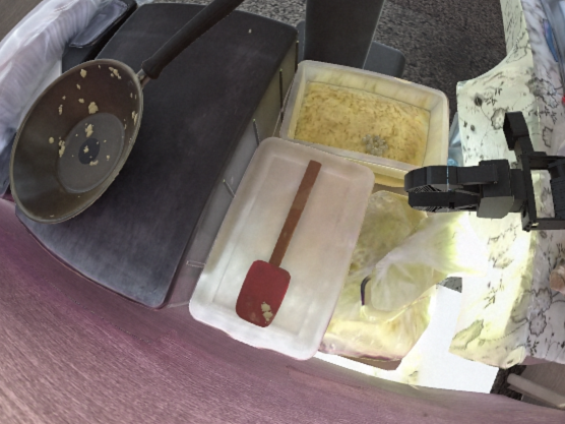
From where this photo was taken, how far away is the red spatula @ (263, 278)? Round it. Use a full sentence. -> The red spatula @ (263, 278) sits 41 cm from the camera.
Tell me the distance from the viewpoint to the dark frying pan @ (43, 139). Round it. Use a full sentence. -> The z-distance from the camera to the dark frying pan @ (43, 139) is 36 cm.
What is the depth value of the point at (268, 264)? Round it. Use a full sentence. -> The picture puts the point at (268, 264) at a depth of 42 cm.
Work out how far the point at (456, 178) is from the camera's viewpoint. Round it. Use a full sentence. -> The point at (456, 178) is at a depth of 33 cm.
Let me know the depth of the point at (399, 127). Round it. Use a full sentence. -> From the look of it, the point at (399, 127) is 55 cm from the camera.
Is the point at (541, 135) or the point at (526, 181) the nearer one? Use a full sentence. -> Of the point at (526, 181) and the point at (541, 135), the one nearer the lens is the point at (526, 181).
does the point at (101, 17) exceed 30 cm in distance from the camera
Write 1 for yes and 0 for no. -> 1
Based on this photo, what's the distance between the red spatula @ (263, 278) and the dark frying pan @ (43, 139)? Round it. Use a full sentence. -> The straight-line distance between the red spatula @ (263, 278) and the dark frying pan @ (43, 139) is 42 cm.
